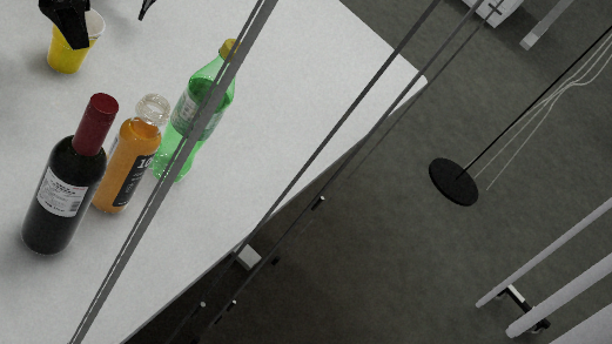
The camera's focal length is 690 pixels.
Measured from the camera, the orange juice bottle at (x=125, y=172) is 84 cm away.
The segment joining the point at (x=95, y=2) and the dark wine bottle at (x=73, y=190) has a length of 55 cm.
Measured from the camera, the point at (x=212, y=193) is 102 cm away.
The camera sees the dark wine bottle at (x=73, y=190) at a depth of 73 cm.
